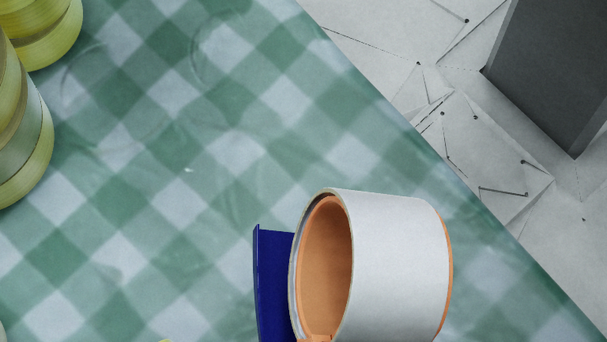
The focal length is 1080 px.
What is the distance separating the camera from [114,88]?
2.598 ft

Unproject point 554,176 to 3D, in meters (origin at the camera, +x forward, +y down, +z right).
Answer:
(0.988, 0.005, 0.230)

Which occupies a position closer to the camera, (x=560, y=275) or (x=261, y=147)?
(x=261, y=147)

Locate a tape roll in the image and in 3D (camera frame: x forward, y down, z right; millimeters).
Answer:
[50,42], at (770, -92, -181)

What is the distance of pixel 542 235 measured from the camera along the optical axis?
96.9 cm

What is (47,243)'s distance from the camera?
754mm

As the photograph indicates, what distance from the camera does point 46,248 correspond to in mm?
753

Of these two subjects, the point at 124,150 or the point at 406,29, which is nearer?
the point at 124,150

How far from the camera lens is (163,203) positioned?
76.4 centimetres

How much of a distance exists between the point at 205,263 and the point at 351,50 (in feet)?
1.139

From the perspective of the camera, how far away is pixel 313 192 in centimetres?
76.7

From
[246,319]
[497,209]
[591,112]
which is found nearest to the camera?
[246,319]

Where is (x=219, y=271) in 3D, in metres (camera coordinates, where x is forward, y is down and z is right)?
(0.748, 0.069, -0.058)

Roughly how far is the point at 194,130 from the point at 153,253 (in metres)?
0.095

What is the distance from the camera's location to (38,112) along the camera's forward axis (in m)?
0.730

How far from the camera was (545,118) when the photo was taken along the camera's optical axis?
98.0 centimetres

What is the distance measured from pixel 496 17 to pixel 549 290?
0.377 m

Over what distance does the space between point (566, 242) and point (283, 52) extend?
0.335 metres
